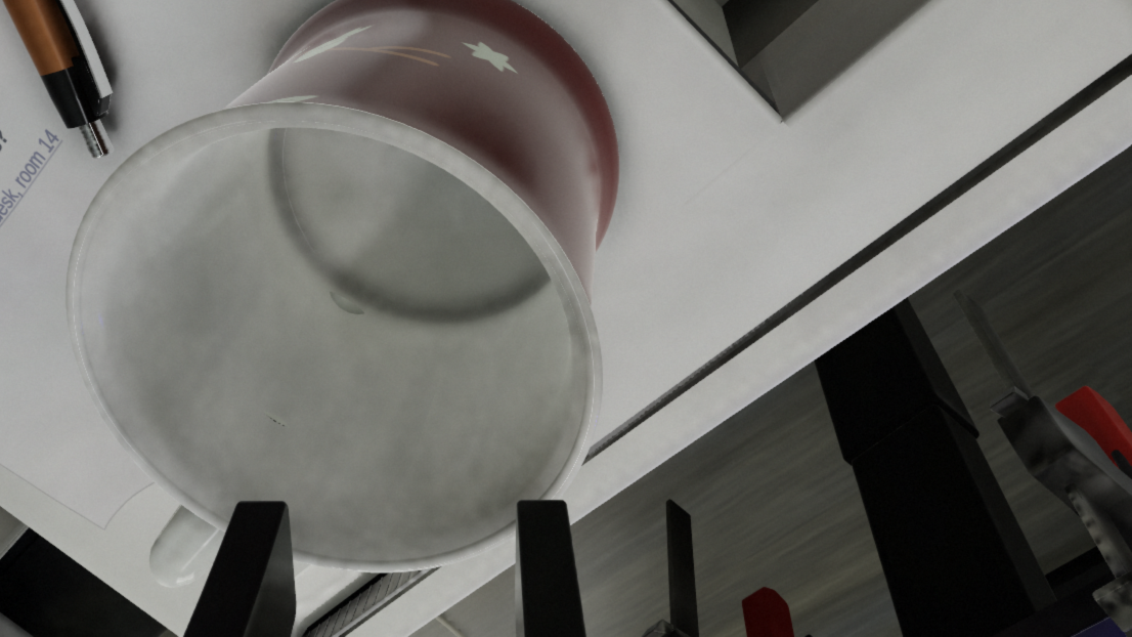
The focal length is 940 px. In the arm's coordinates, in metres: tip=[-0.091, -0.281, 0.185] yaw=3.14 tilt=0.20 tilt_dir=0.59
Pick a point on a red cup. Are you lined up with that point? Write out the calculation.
Red cup: at (308, 242)
Where the gripper would land: (507, 243)
Offset right in the picture ~ -0.053 m
Offset up in the picture ~ -0.003 m
Picture right, in the arm's axes = (cos(yaw), sin(yaw)) = (cos(3.14), sin(3.14)) = (-1.000, 0.002)
Picture up, in the arm's axes = (-sin(yaw), cos(yaw)) = (-0.002, -1.000)
Move = offset right * picture right + offset up * picture up = -0.053 * (-1.000, 0.002) + (-0.003) * (-0.002, -1.000) = (0.053, 0.003) m
New position = tip + move = (-0.091, -0.281) + (0.053, 0.003) = (-0.038, -0.278) m
Distance to move = sqrt(0.053**2 + 0.003**2) = 0.053 m
Lined up (within 0.02 m)? 0.053 >= 0.02, so no
